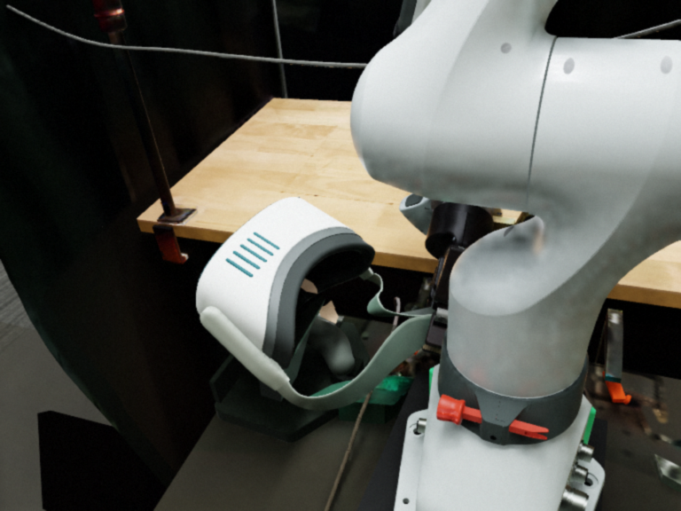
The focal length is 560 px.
1. Find the depth of the headset near (264, 270). Give it in inches. Number only.
21.5
2. For the log: distance between the clamp near (607, 355) and the hand controller near (319, 339) (inches)? Number only.
13.2
3. Tell me by how much pixel (637, 321) is farther from the camera than the clamp near (607, 355). Give it in inches. Number only.
42.8
4. From the camera's point of view, which is nearer: pixel (378, 259) or pixel (280, 420)?
pixel (280, 420)
5. From the camera's point of view, which is nearer: pixel (547, 486) or the hand controller near (319, 339)?
pixel (547, 486)
6. Does pixel (525, 101) appear closer to the camera than pixel (36, 191) in this picture? True or false?
True.
7. Checking: how far is pixel (404, 239) from my camera right now (inches)? Number only.
35.2
